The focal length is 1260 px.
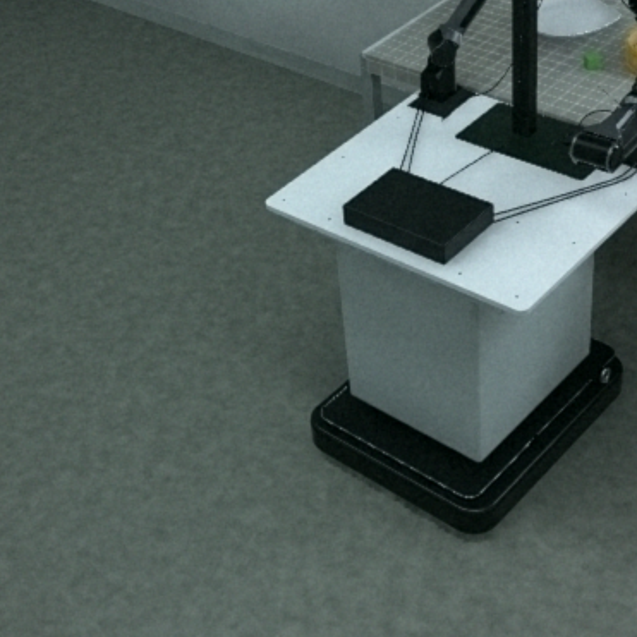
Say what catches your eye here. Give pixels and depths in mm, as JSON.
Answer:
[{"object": "black box", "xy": [445, 225], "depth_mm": 2712}, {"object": "white square plate", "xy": [560, 23], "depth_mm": 3459}]

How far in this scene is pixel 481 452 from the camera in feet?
9.982

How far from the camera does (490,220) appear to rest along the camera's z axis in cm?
277.4

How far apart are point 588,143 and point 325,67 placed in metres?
2.325

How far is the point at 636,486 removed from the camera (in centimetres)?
316.1

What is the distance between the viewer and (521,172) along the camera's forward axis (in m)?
2.939

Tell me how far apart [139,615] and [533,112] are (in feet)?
4.962

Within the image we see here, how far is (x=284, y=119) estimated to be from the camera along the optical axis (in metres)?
4.674

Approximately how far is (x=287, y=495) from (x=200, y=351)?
639 mm

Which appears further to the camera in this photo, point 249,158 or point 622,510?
point 249,158

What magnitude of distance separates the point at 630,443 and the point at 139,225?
1.806 metres

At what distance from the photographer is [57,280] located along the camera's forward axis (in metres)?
4.026

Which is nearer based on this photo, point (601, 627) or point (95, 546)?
point (601, 627)

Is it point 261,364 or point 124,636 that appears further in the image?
point 261,364

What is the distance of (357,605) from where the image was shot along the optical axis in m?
2.961

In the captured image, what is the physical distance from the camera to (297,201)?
2931 mm

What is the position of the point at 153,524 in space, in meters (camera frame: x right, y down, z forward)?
(-0.416, 0.518, 3.201)

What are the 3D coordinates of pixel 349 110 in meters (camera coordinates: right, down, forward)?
(0.116, -0.777, 4.678)
